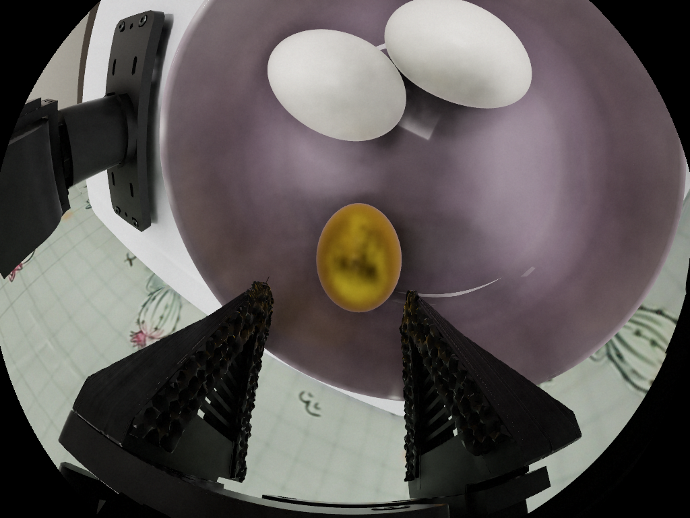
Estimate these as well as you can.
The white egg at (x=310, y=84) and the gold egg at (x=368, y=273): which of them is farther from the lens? The gold egg
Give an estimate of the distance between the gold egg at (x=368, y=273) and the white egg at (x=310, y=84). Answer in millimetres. 78 millimetres
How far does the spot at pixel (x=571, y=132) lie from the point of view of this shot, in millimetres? 73 millimetres
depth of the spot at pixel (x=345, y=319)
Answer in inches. 5.9 inches
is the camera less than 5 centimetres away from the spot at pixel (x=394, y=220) No
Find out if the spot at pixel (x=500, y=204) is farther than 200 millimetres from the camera No
